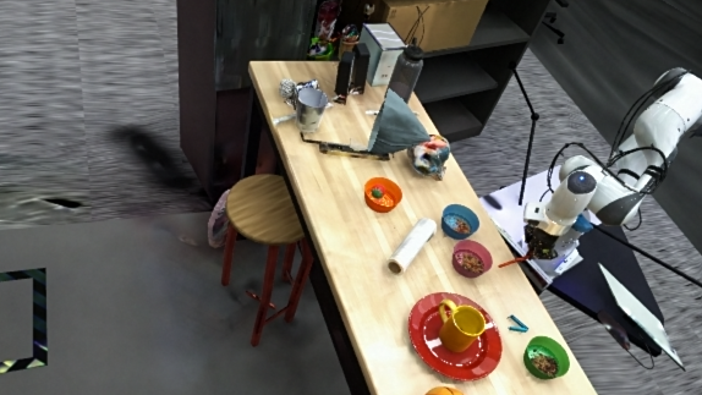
From the image, the width of the yellow mug is estimated at 0.10 m.
The tapered container at (310, 97) and the yellow mug at (453, 327) are 0.90 m apart.
Comparing the yellow mug with the stool at (263, 219), the nearer to the camera is the yellow mug.
